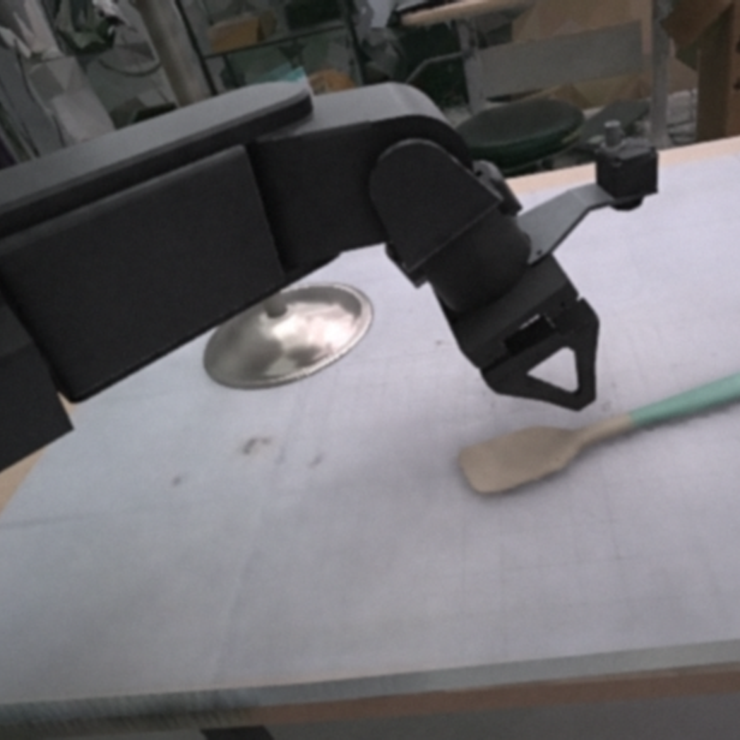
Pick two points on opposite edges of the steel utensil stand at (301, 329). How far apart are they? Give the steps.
True span ≈ 14.9 cm
Opposite edges: (212, 379), (365, 294)
Span in the image = √((365 − 212)² + (379 − 294)²) = 175 px
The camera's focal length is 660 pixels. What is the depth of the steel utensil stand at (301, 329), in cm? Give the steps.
Depth = focal length × true span / span in the image = 660 × 14.9 / 175 = 56.2 cm
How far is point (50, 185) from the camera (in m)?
0.221
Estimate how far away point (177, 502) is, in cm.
42.8
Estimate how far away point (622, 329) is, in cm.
47.7
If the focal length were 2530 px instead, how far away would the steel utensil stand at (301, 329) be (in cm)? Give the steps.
Depth = focal length × true span / span in the image = 2530 × 14.9 / 175 = 215.4 cm
